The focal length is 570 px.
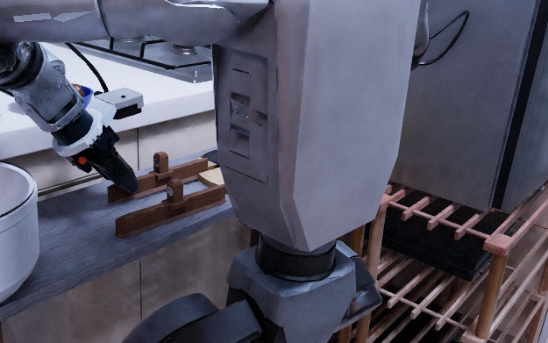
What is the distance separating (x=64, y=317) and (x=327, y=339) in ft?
1.496

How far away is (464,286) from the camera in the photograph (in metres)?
1.491

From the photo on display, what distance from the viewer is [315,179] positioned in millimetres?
537

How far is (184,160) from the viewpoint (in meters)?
0.941

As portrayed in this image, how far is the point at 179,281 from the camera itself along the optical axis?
43.22 inches

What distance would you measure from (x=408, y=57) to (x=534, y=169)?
55.2 centimetres

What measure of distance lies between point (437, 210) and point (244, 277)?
0.810 m

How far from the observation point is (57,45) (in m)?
1.259

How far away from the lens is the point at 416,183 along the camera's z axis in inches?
41.83

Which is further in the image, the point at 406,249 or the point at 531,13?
the point at 406,249

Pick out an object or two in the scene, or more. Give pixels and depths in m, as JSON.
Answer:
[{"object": "batten", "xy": [187, 168], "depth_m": 0.847}]

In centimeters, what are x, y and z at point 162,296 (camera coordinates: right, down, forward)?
(-20.9, 23.6, 107.2)

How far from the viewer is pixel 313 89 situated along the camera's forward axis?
19.36 inches

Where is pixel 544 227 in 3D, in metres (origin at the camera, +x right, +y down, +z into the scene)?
(0.682, 0.142, 1.430)

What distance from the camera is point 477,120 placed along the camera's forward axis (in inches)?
37.88

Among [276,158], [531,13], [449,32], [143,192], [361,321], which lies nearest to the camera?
[276,158]

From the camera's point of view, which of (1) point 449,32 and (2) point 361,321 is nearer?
(1) point 449,32

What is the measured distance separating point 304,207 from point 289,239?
46 mm
